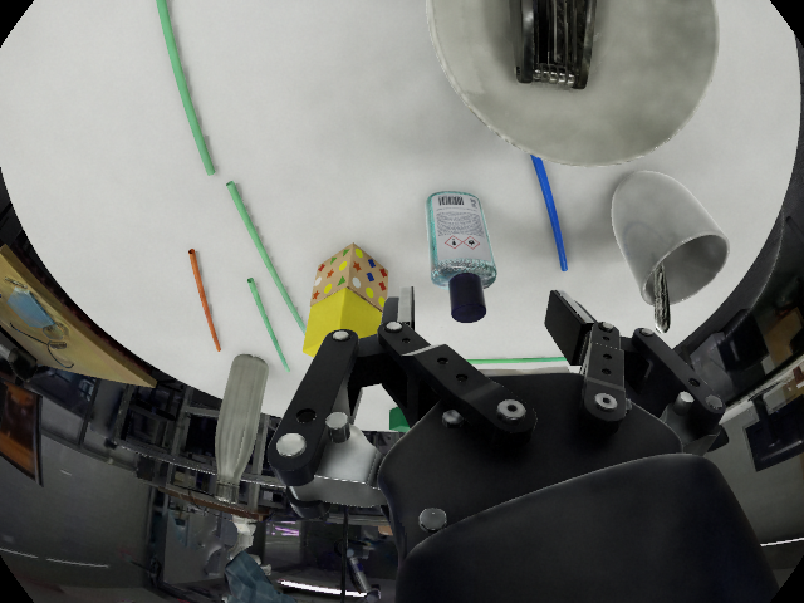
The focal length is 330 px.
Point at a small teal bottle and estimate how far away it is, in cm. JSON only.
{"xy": [457, 240], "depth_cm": 22.3}
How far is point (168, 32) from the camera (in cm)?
12.9
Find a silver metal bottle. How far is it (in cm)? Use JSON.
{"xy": [239, 397], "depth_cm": 46.3}
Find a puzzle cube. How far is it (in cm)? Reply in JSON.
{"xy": [362, 278], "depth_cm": 30.0}
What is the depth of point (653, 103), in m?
0.124
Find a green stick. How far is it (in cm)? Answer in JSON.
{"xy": [244, 217], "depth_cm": 27.3}
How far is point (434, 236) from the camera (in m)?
0.232
